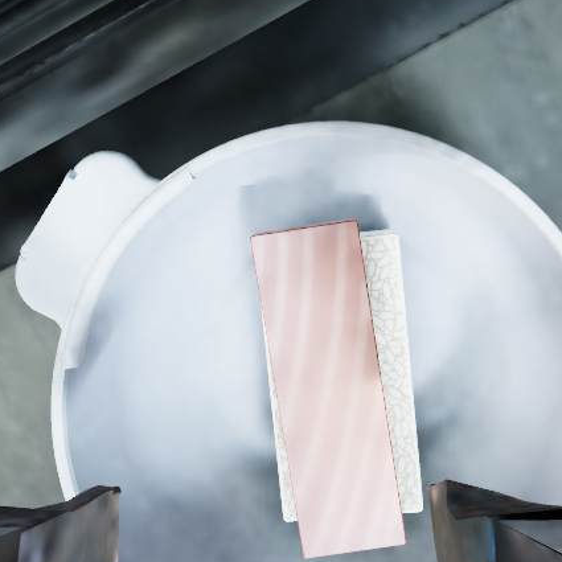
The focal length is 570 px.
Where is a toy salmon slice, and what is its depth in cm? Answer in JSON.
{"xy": [336, 447], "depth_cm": 13.2}
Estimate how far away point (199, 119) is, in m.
0.174
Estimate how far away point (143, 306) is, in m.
0.151
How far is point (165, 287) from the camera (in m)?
0.155
